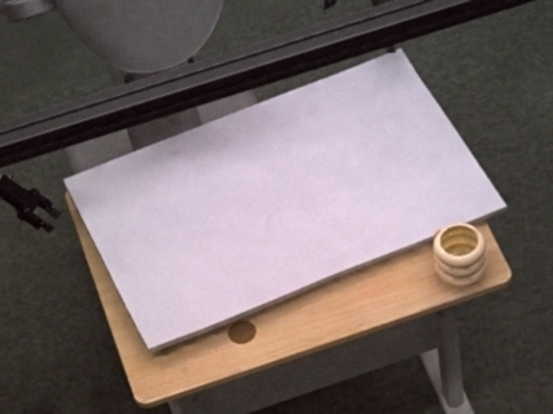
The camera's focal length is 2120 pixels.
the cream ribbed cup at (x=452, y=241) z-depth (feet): 14.1
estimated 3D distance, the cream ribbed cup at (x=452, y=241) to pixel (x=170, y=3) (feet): 2.4
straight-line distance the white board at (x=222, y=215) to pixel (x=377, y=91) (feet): 1.5
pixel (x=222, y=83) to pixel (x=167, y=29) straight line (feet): 5.2
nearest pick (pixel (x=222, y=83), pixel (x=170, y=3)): pixel (x=222, y=83)
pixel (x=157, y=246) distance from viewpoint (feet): 14.3
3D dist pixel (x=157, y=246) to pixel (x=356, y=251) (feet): 1.3
